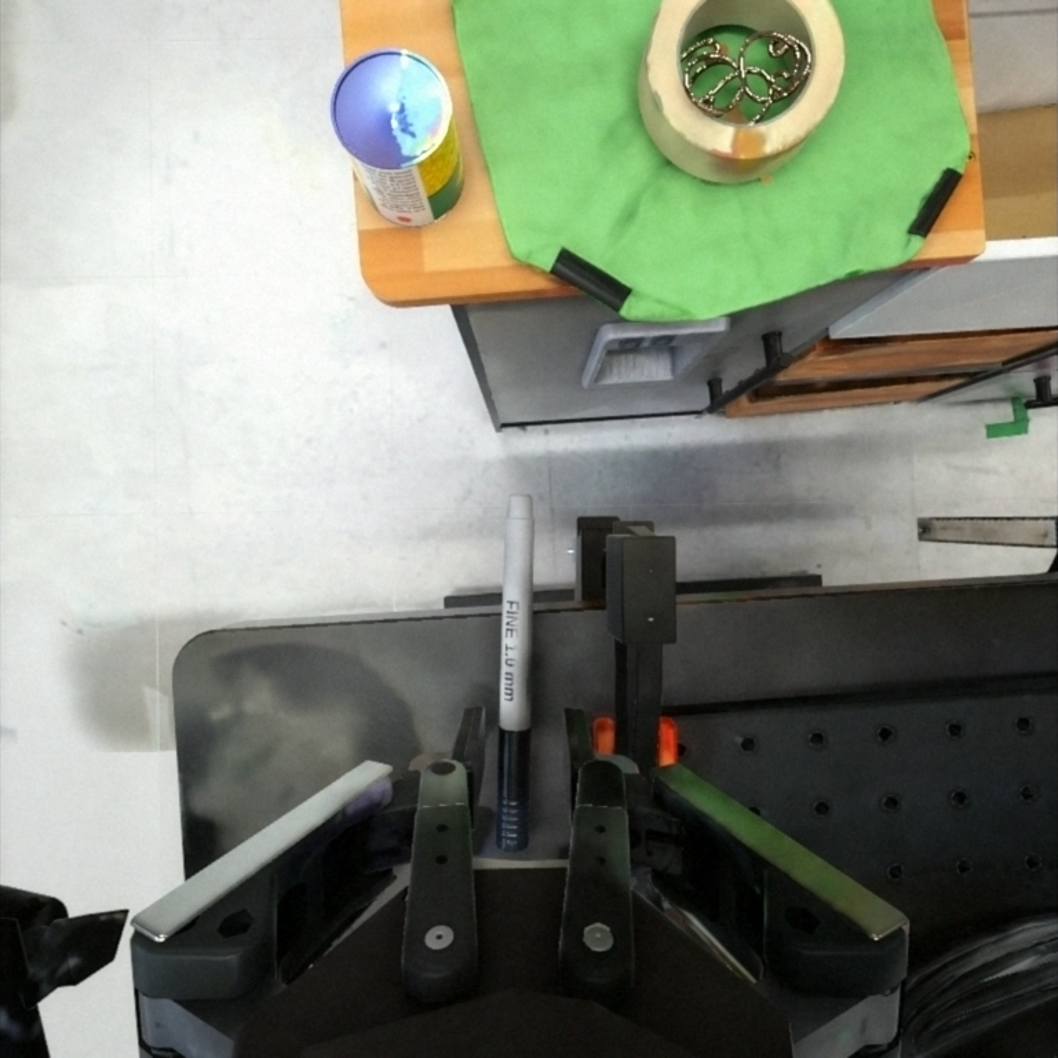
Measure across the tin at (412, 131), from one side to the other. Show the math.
True size ~ 6.1 cm
Opposite edges: (351, 162), (453, 111)
Size in pixels = sqrt((453 - 351)**2 + (162 - 111)**2) = 114 px
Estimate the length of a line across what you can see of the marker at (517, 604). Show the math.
True size ~ 8.8 cm
Opposite edges: (515, 731), (519, 493)
Size in pixels = sqrt((519 - 515)**2 + (731 - 493)**2) = 238 px
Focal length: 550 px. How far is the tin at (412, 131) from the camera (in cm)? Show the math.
Distance from the camera = focal length * true size / size in pixels = 550 * 6.1 / 114 = 29.4 cm
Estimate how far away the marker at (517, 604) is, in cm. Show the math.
Distance from the camera = focal length * true size / size in pixels = 550 * 8.8 / 238 = 20.3 cm
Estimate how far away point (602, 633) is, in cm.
21.3
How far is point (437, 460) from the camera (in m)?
0.92
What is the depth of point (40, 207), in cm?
92.3
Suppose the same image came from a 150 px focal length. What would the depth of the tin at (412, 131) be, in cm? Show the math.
Distance from the camera = focal length * true size / size in pixels = 150 * 6.1 / 114 = 8.0 cm
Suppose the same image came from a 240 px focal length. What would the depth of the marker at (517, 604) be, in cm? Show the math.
Distance from the camera = focal length * true size / size in pixels = 240 * 8.8 / 238 = 8.9 cm
